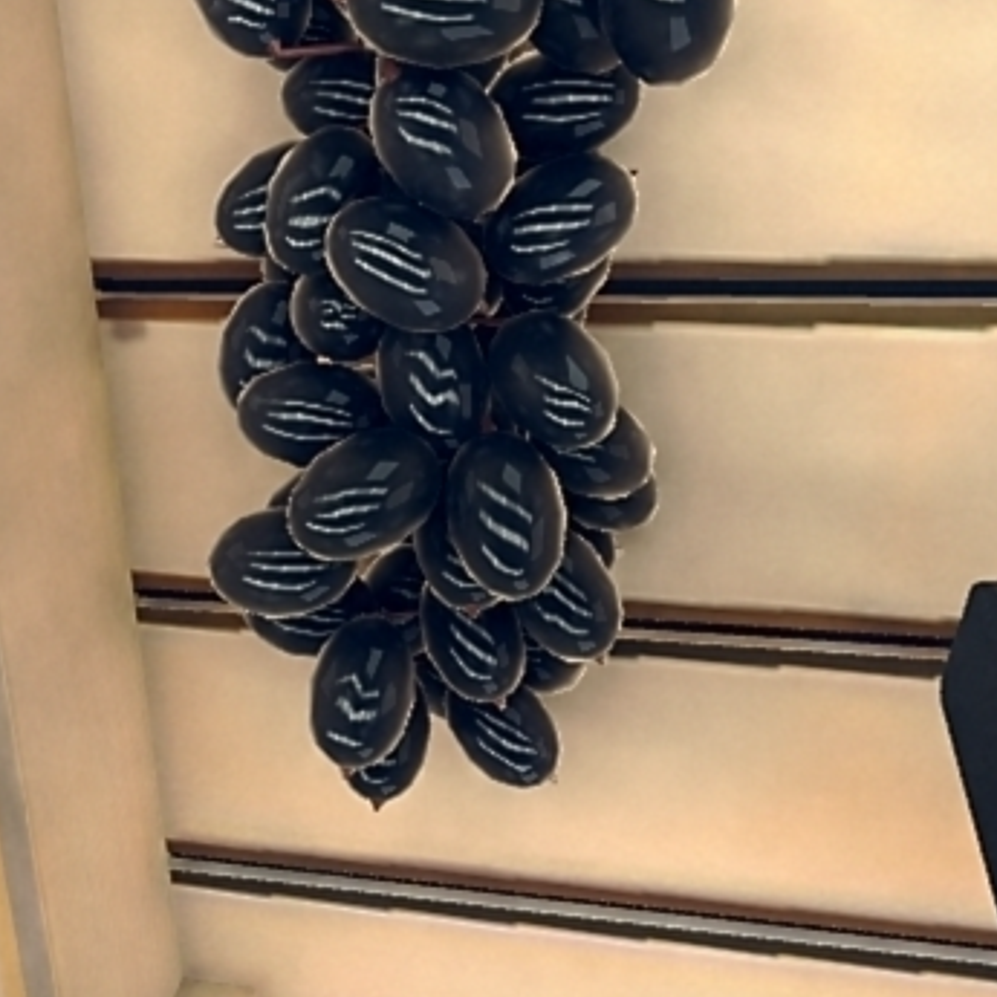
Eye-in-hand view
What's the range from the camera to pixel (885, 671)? 24.7 centimeters.
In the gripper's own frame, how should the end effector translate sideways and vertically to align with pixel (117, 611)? 6.0 centimeters left; 11.7 centimeters down.
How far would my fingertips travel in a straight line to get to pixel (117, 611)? 17.9 centimeters.
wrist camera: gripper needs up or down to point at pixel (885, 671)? Down.
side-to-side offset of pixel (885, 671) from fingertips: 10.0 centimeters right.
